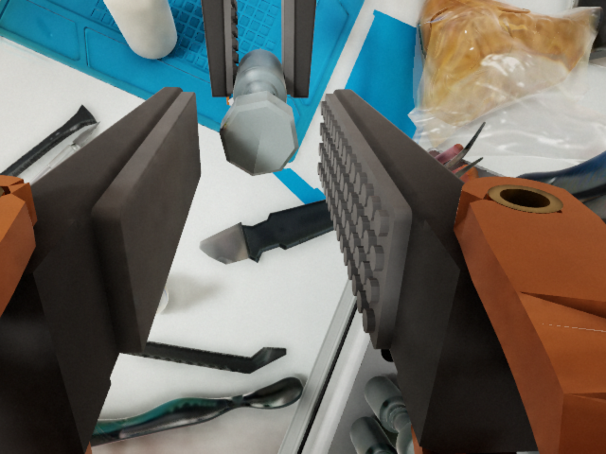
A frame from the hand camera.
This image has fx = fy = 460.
**Can you tell me whether the grey screwdriver at (256, 141) or the black handled knife at (271, 232) is closer to the camera?**
the grey screwdriver

**Estimate depth: the dark grey spudger at (28, 157). Report lengths in cm.**
29.7 centimetres

**Which is closest to the camera between the small blue strip at (297, 189) and pixel (558, 361)?**
pixel (558, 361)

**Which has more distance from the camera: pixel (202, 78) or pixel (342, 424)?**
pixel (202, 78)

**Could you check if pixel (143, 127) is closer to the camera than 11 centimetres?**
yes

